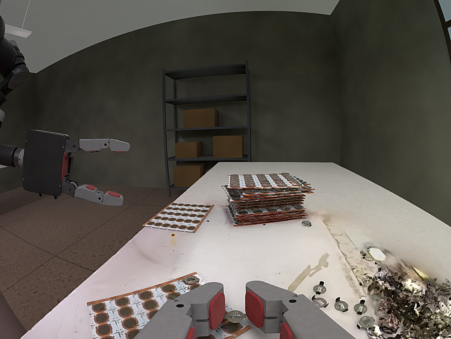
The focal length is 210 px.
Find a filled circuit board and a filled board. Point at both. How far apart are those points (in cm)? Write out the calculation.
Filled circuit board: at (261, 210), depth ~ 41.2 cm
Filled board: at (279, 180), depth ~ 42.5 cm
Gap across the image ~ 7.2 cm
Depth gap = 42.5 - 41.2 = 1.3 cm
Total distance = sqrt(gap across the image**2 + depth gap**2) = sqrt(7.2**2 + 1.3**2) = 7.3 cm
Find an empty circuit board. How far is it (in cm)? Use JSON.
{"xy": [181, 219], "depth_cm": 43.6}
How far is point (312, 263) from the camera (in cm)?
26.6
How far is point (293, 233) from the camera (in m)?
0.363
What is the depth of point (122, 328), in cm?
15.2
